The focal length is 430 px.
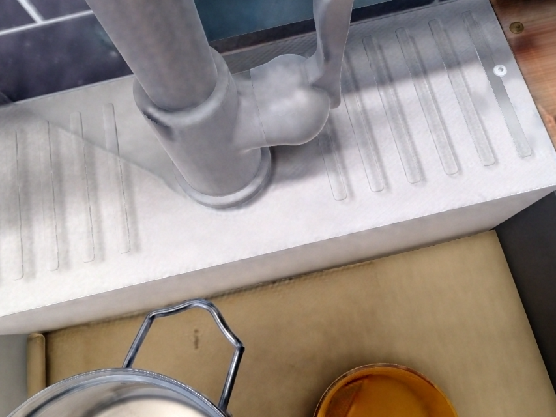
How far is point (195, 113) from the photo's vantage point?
0.486 feet

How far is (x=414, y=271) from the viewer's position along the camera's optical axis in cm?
29.0

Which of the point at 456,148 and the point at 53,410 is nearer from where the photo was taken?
the point at 53,410

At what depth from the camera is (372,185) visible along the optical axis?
0.211m

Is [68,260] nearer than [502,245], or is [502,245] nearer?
[68,260]

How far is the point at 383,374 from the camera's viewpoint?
0.883 feet

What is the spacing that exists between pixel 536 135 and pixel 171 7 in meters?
0.187

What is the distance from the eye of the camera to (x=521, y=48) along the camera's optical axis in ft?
0.743

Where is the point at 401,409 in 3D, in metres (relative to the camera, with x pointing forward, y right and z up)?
(0.264, 0.075, -0.123)

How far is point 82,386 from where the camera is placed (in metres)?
0.137

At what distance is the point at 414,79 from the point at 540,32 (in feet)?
0.239

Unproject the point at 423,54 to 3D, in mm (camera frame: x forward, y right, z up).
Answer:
(230, 77, 82)

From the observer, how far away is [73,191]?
223 mm

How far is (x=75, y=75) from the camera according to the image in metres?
0.229

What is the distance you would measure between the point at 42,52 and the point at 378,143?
0.554ft

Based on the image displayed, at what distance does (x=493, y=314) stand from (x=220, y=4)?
24.3 cm

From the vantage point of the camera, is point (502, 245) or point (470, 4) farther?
point (502, 245)

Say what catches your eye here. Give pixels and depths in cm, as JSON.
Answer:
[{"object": "silver metal pot", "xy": [128, 383], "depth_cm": 14.3}, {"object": "tap lever", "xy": [304, 105], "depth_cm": 16.5}]
